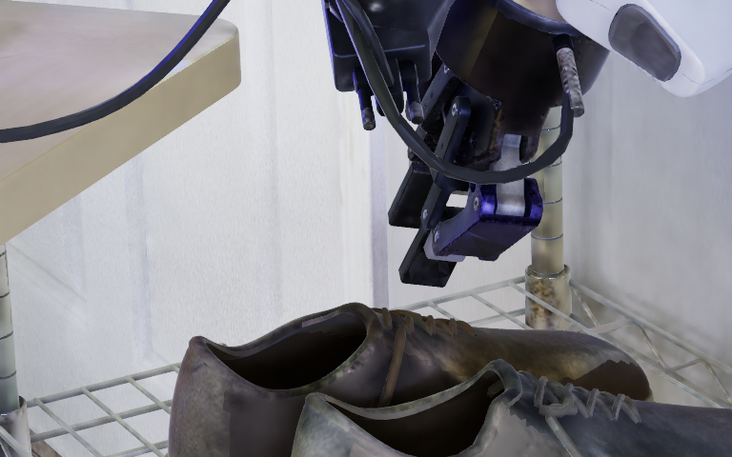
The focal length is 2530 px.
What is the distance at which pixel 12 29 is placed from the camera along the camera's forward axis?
101.3 centimetres

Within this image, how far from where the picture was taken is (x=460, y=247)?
1062mm

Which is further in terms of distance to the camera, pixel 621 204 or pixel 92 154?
pixel 621 204

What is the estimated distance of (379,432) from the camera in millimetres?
1292

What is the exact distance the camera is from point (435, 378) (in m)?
1.34

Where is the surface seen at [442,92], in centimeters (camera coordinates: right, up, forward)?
(3.3, 5.8, 107.8)

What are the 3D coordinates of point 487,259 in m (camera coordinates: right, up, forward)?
(0.052, -0.013, 1.079)

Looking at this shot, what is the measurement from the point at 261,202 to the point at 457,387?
32.82 inches

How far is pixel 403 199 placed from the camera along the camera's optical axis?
1134 millimetres

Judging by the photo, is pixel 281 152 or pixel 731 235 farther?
pixel 281 152

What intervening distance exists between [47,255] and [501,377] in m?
1.34

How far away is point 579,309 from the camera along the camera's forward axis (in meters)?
1.70

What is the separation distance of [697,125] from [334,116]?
473 millimetres

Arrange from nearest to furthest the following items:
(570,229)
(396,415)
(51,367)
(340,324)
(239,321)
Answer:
(396,415) → (340,324) → (570,229) → (239,321) → (51,367)

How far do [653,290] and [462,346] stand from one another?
0.966ft

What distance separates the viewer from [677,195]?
5.185ft

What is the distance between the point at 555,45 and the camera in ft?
3.27
